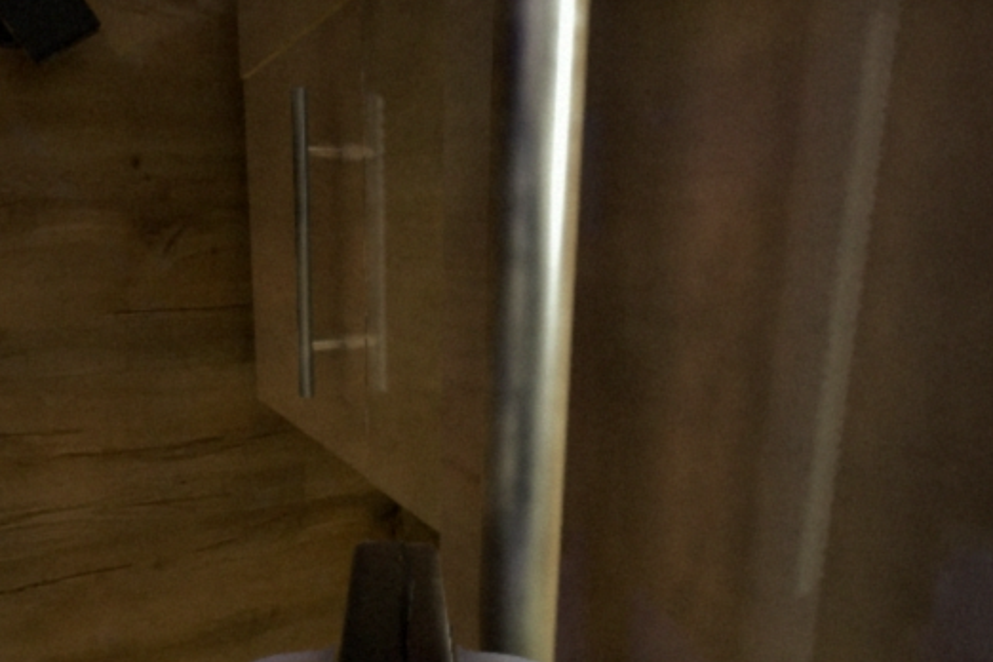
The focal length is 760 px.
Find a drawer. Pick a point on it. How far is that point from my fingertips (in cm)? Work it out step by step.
Where the fingertips would meet: pixel (397, 602), depth ≈ 11.0 cm
Drawer: pixel (301, 134), depth ≈ 47.9 cm
Ahead = object depth − fingertip depth = 47.9 − 11.0 = 36.9 cm
Right of the fingertips ≈ -6.1 cm
Down from the fingertips ≈ -20.6 cm
Total distance = √(ahead² + right² + down²) = √(36.9² + (-6.1)² + (-20.6)²) = 42.7 cm
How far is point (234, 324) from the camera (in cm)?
83.1
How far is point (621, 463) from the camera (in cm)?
12.0
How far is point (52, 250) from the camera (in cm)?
74.1
